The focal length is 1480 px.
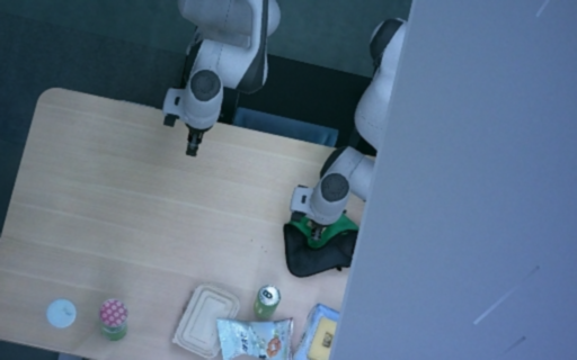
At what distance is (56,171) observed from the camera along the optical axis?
385.5 centimetres

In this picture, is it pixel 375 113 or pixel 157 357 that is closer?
pixel 375 113

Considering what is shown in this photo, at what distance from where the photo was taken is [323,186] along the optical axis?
139.35 inches

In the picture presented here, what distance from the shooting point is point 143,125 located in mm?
3920

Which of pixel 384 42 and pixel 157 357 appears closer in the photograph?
pixel 384 42

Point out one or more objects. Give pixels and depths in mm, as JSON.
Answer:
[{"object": "snack bag", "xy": [274, 344], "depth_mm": 3758}, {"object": "round disc", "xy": [62, 307], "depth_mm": 3749}, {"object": "green drink can", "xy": [268, 305], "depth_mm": 3661}]

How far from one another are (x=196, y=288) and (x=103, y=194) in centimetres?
36.3

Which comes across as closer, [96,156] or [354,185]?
[354,185]

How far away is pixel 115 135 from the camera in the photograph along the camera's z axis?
153.65 inches

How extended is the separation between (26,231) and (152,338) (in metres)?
0.429

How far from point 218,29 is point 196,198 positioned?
463mm

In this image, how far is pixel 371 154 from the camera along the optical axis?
4.231m

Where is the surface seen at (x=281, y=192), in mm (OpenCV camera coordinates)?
(-19, 34, 3907)

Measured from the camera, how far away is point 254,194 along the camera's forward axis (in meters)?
3.898

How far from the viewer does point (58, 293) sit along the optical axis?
376.0 centimetres

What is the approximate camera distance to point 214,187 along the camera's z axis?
12.766 feet

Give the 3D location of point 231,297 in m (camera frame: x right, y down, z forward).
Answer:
(-0.145, 0.299, 3.750)

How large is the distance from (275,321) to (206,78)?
0.785 meters
